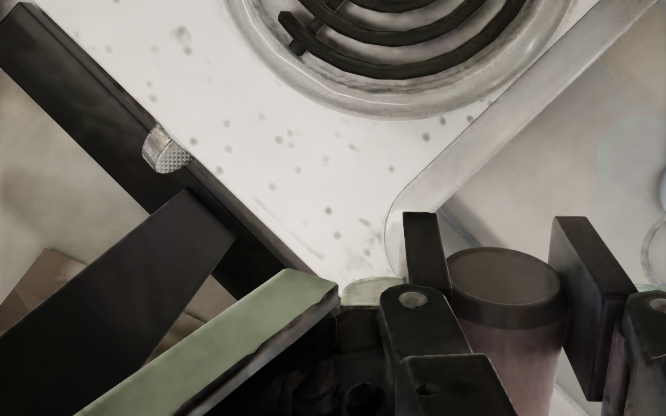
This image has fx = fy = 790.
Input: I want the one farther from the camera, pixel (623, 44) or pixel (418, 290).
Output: pixel (623, 44)
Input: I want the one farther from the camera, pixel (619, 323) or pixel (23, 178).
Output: pixel (23, 178)
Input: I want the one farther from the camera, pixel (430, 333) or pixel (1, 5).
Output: pixel (1, 5)
